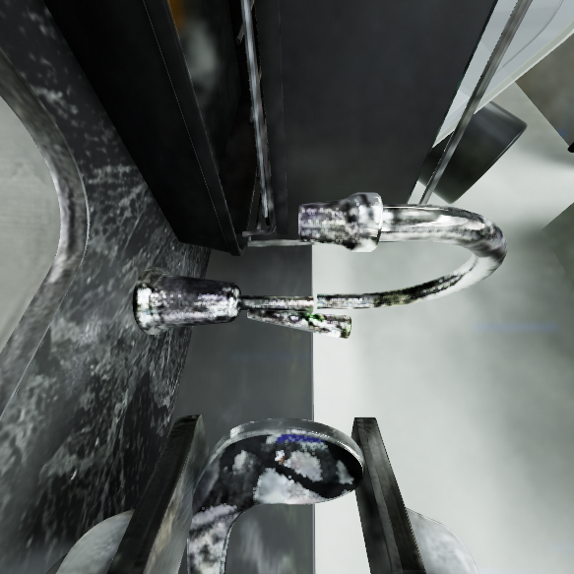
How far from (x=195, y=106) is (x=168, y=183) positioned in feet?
0.17

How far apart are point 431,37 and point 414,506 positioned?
24.9 cm

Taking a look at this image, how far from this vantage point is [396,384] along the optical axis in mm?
208

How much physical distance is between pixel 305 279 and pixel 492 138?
17.9 centimetres

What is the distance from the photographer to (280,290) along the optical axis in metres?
0.24

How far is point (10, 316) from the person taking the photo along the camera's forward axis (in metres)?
0.10

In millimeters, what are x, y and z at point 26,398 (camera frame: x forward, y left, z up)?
(88, 87, -38)

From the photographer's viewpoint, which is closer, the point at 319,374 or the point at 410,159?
the point at 410,159

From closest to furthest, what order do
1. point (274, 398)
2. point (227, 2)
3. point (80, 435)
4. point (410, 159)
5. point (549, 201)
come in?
point (80, 435), point (410, 159), point (274, 398), point (227, 2), point (549, 201)

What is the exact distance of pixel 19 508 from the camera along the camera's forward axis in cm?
8.5

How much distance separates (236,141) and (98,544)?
30.7 cm

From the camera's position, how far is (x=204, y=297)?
14.9 cm

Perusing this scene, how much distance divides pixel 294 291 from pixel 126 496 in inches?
6.82

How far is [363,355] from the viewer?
22.1cm

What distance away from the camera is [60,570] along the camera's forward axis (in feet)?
0.17

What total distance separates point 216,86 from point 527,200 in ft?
1.20

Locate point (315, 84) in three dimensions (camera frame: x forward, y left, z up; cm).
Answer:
(11.1, -1.2, 8.4)

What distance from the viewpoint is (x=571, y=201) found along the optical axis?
307 millimetres

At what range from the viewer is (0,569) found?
0.262 ft

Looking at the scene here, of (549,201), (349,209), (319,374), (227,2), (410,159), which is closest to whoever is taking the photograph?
(349,209)

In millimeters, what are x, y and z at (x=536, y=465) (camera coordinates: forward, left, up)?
(177, -175, -125)

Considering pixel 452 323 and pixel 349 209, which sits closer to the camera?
pixel 349 209

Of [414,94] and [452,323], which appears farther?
[452,323]
